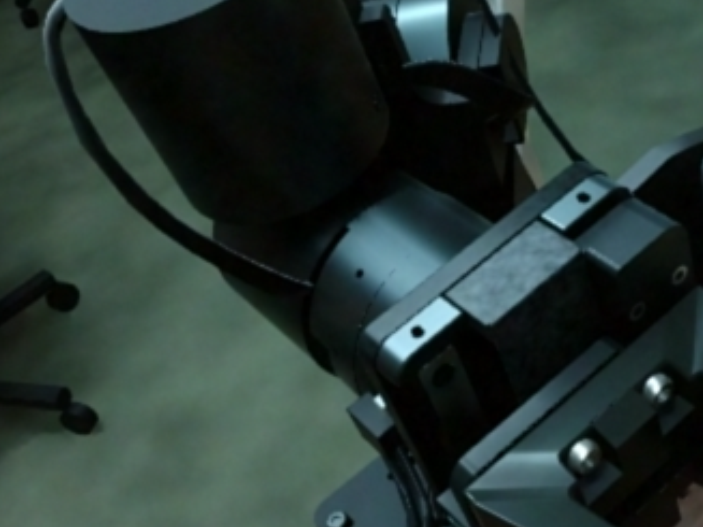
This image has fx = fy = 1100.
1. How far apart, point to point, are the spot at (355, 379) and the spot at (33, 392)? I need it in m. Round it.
~1.63 metres.
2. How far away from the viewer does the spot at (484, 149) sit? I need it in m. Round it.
~0.33 metres.
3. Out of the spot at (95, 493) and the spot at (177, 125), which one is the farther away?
The spot at (95, 493).
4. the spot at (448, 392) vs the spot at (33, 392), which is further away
The spot at (33, 392).
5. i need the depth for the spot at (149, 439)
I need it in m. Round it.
~1.79 metres.
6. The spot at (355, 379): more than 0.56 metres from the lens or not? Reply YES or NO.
NO.
